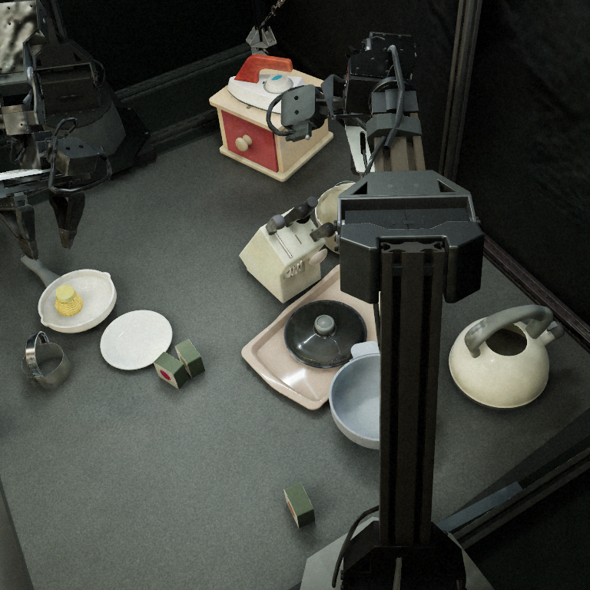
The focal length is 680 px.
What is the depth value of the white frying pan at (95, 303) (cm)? Around 100.7 cm
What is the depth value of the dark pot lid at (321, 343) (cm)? Around 91.4 cm
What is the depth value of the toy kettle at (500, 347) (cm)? Around 91.0 cm
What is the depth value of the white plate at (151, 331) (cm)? Around 96.8 cm
